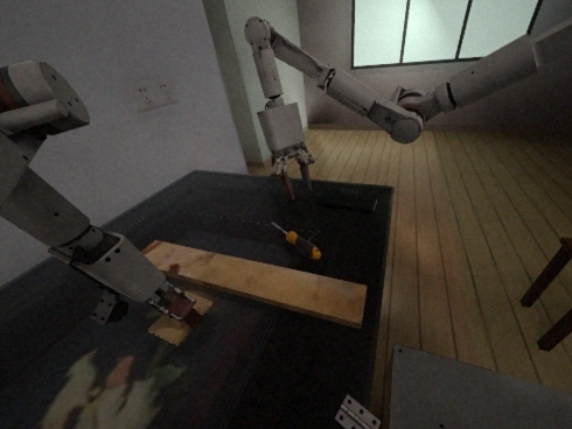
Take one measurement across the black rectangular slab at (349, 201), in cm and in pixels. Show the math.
True size ~ 17.7 cm
Edge pixels: (317, 197), (375, 205)
Size in pixels = sqrt((375 - 317)**2 + (205 - 197)**2) = 59 px
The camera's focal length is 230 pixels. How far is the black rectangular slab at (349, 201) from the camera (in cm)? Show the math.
Depth = focal length * true size / size in pixels = 230 * 17.7 / 59 = 69.0 cm
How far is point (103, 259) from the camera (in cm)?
22.8
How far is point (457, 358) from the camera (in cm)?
107.9
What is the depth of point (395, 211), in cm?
204.4
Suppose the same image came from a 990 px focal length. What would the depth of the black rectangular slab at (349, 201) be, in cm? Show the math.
Depth = focal length * true size / size in pixels = 990 * 17.7 / 59 = 297.0 cm
